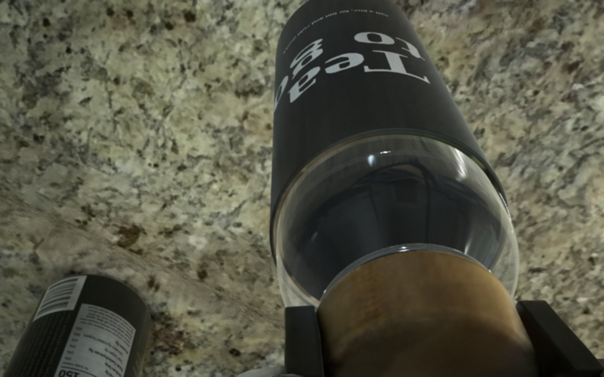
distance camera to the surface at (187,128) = 470 millimetres.
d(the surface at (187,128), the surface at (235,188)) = 58 millimetres.
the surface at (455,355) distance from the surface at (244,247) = 379 millimetres.
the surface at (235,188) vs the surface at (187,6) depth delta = 68 millimetres.
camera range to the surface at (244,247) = 509 millimetres.
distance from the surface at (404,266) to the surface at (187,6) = 323 millimetres.
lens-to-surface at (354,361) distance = 139 millimetres.
